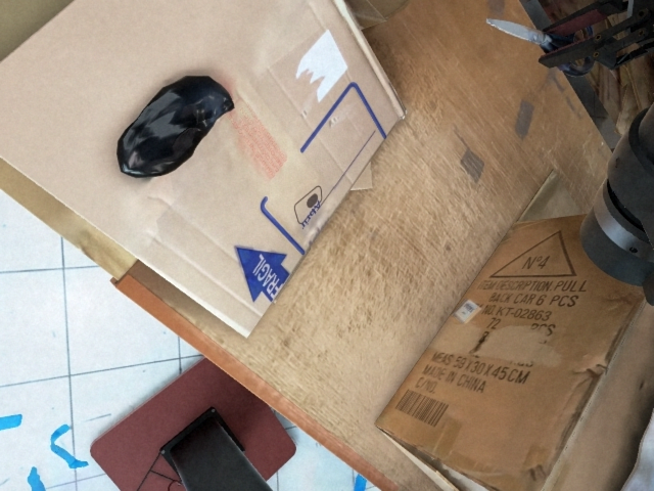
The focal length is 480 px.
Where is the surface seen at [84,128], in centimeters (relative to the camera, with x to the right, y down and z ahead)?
(-22.4, -10.8, 43.9)

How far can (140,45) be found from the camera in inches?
17.92

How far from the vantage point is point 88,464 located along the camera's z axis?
134.7cm

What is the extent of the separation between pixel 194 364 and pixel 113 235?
3.496 feet

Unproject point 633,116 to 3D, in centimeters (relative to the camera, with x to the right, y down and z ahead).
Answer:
(130.3, -55.0, 202.8)

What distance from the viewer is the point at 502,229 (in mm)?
864

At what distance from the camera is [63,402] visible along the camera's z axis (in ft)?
4.33

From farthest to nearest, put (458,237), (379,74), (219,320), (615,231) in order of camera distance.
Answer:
(458,237) > (379,74) > (219,320) > (615,231)

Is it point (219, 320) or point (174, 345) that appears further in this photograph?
point (174, 345)

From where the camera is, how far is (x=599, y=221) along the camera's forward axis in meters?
0.28

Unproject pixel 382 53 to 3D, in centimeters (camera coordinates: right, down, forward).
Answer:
(8.6, -29.8, 74.0)

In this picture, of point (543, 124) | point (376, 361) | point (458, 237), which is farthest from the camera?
point (543, 124)

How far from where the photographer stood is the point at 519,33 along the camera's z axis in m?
0.56

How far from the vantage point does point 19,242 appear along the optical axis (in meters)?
1.27

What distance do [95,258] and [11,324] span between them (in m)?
0.93

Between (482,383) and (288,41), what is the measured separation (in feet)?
1.64

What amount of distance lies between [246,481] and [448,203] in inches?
30.68

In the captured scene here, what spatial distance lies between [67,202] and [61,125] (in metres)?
0.07

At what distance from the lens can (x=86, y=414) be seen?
134.7 cm

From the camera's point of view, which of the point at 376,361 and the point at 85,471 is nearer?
the point at 376,361

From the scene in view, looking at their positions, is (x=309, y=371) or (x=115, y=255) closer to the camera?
(x=115, y=255)

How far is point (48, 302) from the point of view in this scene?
1.30m

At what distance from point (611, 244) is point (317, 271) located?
44.7 cm
